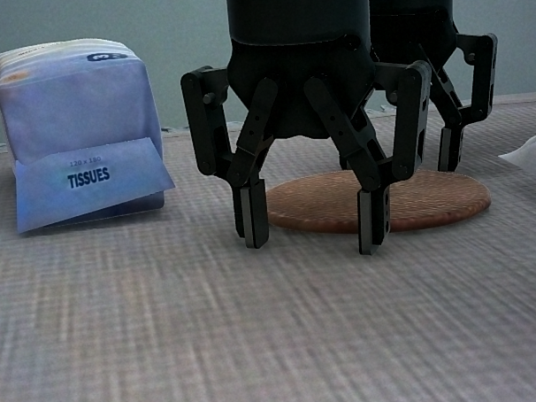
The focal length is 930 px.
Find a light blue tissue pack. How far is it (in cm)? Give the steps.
Location: (73, 140)
Edges: (5, 142), (158, 117)
Span in pixels = √((158 − 5)² + (142 − 117)²) = 155 px
Real span ≈ 10.3 cm
Depth = focal length × real span / span in pixels = 930 × 10.3 / 155 = 61.8 cm
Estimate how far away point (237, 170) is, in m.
0.53
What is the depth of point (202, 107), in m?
0.52
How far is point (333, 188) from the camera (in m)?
0.65
